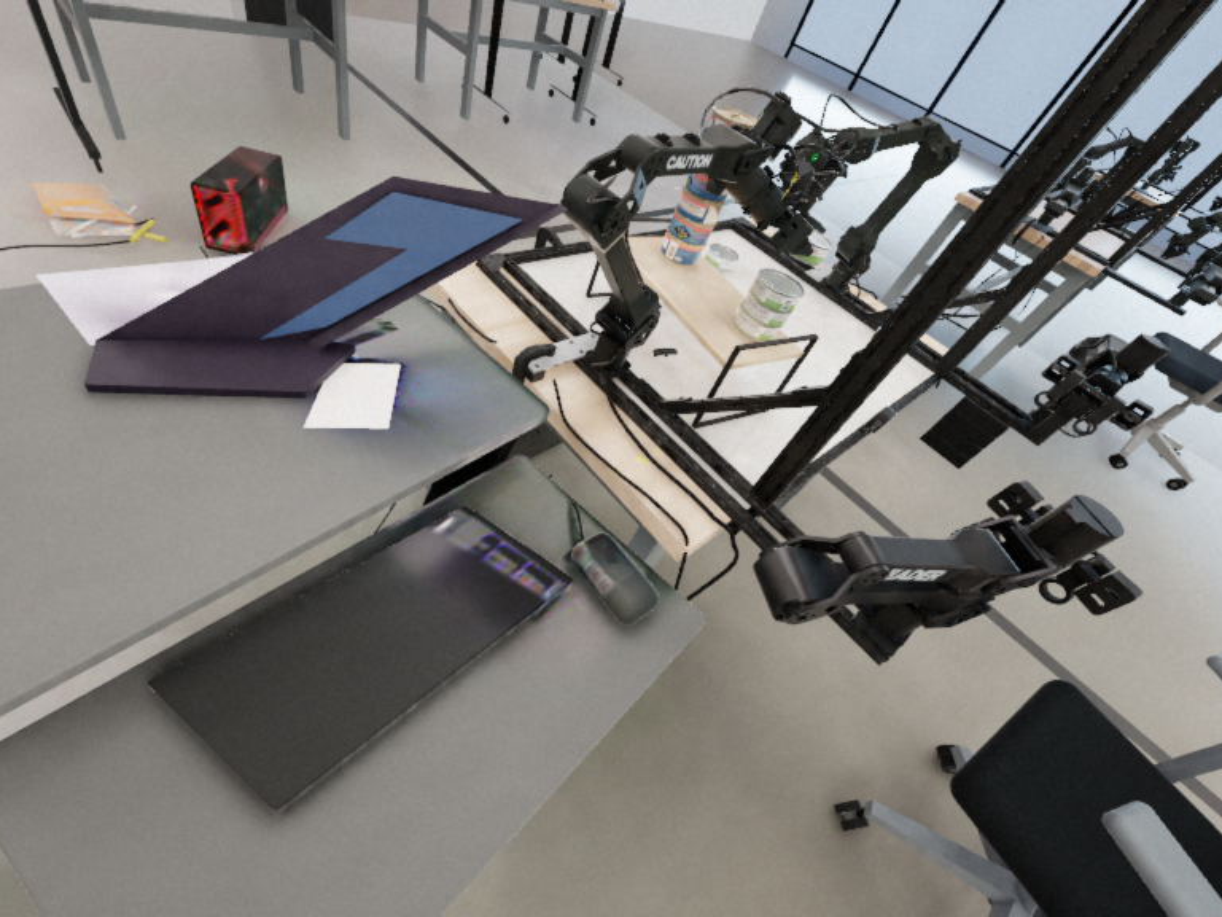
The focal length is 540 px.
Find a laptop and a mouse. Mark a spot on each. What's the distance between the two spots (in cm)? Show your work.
Laptop: at (250, 308), depth ≈ 59.7 cm
Mouse: at (618, 599), depth ≈ 61.2 cm
Gap across the image ≈ 52.5 cm
Depth gap = 61.2 - 59.7 = 1.5 cm
Total distance = √(gap across the image² + depth gap²) = √(52.5² + 1.5²) = 52.5 cm
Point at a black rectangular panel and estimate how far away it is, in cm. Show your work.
Location: (336, 659)
Edge pixels: (323, 583), (417, 705)
Size in the image = √((417 - 323)² + (705 - 583)²) = 154 px
True size ≈ 15.7 cm
Depth = focal length × true size / size in the image = 540 × 15.7 / 154 = 55.1 cm
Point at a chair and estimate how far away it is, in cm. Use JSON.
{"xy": [1046, 784], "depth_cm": 105.0}
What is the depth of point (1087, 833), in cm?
100.5
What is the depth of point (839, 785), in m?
1.430
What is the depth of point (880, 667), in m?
1.710
